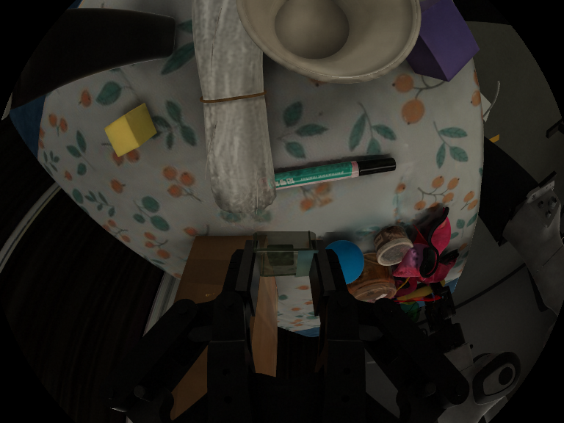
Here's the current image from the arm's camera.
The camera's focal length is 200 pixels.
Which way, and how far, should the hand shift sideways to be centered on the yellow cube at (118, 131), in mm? 153mm to the left.
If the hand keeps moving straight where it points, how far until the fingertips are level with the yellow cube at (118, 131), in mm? About 73mm.
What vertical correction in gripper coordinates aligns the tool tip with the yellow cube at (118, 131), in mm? 74mm up.
